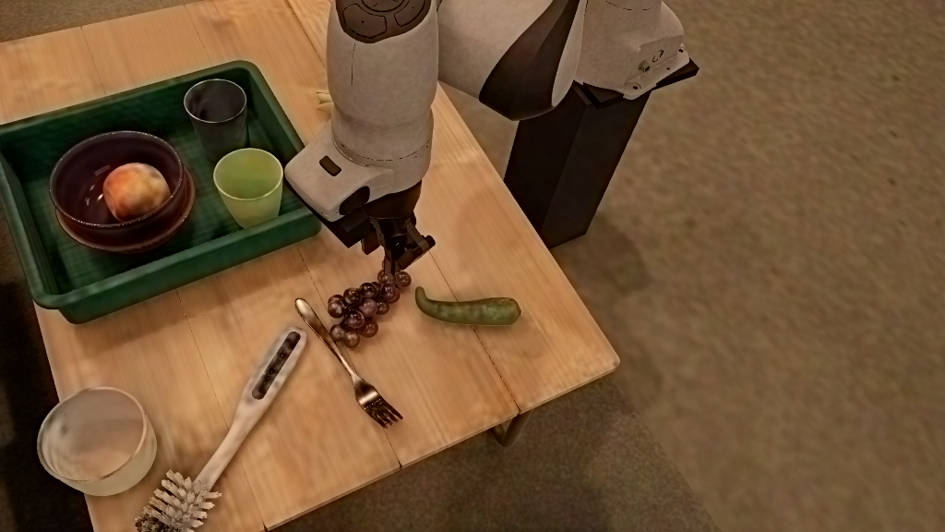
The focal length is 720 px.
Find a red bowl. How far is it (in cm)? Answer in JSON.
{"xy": [71, 233], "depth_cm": 82.2}
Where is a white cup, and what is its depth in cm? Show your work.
Position in the image: (113, 426)
Edge pixels: (71, 394), (120, 492)
Size in the image = sqrt((120 - 71)^2 + (492 - 394)^2) = 110 px
True size: about 10.6 cm
Distance = focal length * true size / size in the image = 720 * 10.6 / 110 = 69.4 cm
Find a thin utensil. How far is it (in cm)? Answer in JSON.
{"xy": [361, 389], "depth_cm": 81.8}
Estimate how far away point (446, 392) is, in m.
0.83
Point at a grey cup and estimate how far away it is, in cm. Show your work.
Position in the image: (218, 129)
Edge pixels: (194, 129), (247, 107)
Size in the image = sqrt((247 - 194)^2 + (129 - 107)^2) = 57 px
True size: about 7.1 cm
Distance = focal length * true size / size in the image = 720 * 7.1 / 57 = 89.7 cm
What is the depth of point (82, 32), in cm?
105.8
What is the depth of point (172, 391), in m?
0.79
